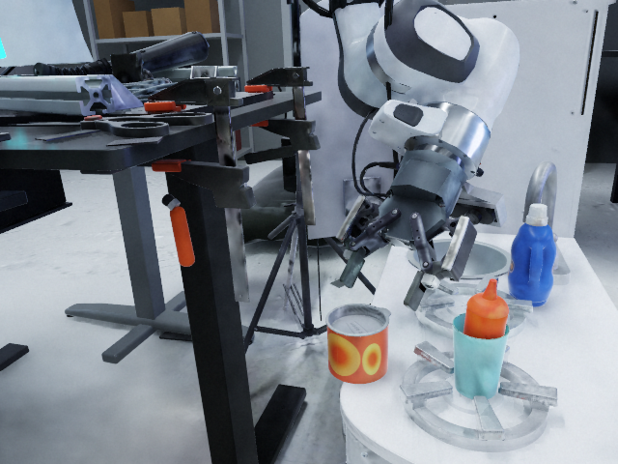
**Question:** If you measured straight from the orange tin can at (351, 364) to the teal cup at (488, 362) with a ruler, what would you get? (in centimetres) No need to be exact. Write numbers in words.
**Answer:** Thirteen centimetres.

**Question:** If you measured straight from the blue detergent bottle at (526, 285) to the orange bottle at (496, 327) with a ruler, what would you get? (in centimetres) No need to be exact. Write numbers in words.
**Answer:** Twenty-three centimetres.

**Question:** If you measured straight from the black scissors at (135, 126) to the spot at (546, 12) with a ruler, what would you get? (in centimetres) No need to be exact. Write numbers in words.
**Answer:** Sixty-four centimetres.

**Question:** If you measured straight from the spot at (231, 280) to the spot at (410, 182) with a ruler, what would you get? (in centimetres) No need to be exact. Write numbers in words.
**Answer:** Thirty-six centimetres.

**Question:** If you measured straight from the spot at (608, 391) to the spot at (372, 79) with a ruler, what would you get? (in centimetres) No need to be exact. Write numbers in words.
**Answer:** Forty-one centimetres.

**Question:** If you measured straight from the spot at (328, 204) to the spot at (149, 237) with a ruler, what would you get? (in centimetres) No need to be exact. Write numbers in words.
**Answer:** Fifty-eight centimetres.

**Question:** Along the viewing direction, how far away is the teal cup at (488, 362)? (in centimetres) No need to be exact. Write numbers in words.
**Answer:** Forty-three centimetres.

